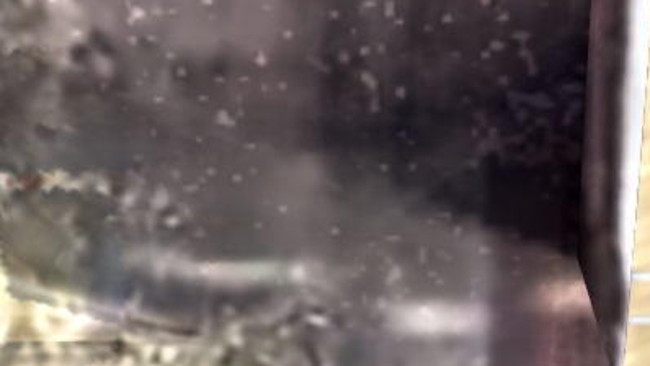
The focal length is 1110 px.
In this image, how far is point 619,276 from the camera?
16.5 cm

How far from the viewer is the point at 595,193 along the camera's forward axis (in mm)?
184

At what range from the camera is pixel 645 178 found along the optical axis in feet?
0.494

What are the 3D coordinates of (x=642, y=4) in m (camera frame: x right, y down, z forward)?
(0.042, -0.023, 0.146)

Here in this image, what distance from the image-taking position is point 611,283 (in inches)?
6.75

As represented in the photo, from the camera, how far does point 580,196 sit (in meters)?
0.200

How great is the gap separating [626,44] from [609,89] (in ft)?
0.046

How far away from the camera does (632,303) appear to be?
159 millimetres

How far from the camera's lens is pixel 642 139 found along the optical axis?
0.486ft

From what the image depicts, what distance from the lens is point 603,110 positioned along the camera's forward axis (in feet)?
0.576

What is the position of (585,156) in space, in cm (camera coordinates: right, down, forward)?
(4.5, -0.5, 19.3)

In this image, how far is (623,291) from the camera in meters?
0.163

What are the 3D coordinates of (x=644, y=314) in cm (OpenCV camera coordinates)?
(4.6, 1.9, 16.0)
